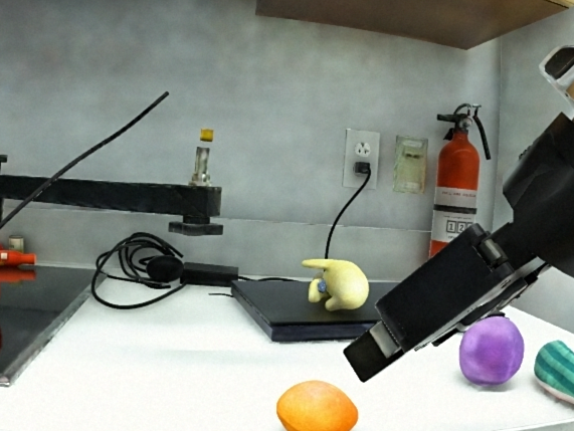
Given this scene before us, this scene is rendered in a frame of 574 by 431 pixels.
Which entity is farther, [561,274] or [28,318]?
[561,274]

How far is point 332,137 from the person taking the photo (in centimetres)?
95.2

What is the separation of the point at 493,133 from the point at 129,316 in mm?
828

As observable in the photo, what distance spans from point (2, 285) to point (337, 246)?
598mm

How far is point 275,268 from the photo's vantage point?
3.067 feet

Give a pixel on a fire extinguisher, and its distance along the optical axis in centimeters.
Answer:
(452,162), 89.8 centimeters

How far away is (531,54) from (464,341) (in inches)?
26.78

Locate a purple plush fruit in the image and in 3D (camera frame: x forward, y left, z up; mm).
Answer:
(498, 342), at (423, -195, -115)

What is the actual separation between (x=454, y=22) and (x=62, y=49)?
2.383 ft

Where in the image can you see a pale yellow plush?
(339, 280)

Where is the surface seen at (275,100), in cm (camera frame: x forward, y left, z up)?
(92.7, 2.0, 21.6)

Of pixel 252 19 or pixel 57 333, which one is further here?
pixel 252 19

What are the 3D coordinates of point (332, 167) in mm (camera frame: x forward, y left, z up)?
(957, -87, 93)

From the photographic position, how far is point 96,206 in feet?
1.34

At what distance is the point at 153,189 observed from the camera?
389 mm

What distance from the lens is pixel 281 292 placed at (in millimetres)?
696

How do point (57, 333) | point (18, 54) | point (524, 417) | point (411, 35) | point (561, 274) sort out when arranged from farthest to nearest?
point (411, 35)
point (18, 54)
point (561, 274)
point (57, 333)
point (524, 417)

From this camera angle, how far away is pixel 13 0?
817 mm

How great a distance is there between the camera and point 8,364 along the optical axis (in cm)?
38.2

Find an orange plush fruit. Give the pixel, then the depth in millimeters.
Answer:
[315, 408], 312 millimeters

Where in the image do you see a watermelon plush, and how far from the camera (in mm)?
(570, 362), 402 mm

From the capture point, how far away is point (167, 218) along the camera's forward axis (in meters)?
0.89
